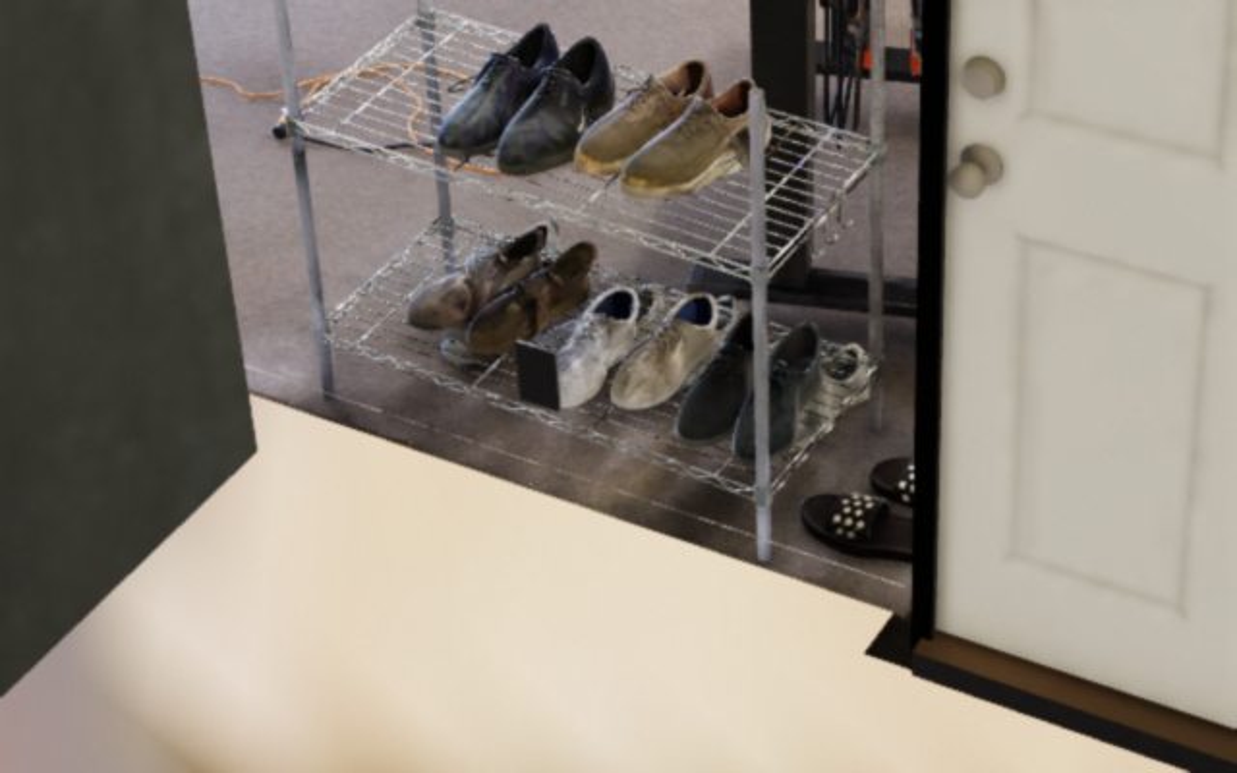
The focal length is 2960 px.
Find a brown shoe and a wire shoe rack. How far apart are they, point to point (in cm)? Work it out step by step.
Brown shoe: at (549, 285), depth ≈ 506.1 cm
Wire shoe rack: at (294, 132), depth ≈ 489.2 cm
Gap across the image ≈ 48.4 cm
Depth gap = 506.1 - 489.2 = 16.9 cm
Distance = sqrt(gap across the image^2 + depth gap^2) = sqrt(48.4^2 + 16.9^2) = 51.3 cm
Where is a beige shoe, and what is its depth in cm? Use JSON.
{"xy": [660, 352], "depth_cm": 492.9}
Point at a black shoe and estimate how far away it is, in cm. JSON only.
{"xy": [540, 126], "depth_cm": 469.9}
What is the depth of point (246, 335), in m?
5.401
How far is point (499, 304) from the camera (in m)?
5.070
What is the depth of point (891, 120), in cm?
586.8
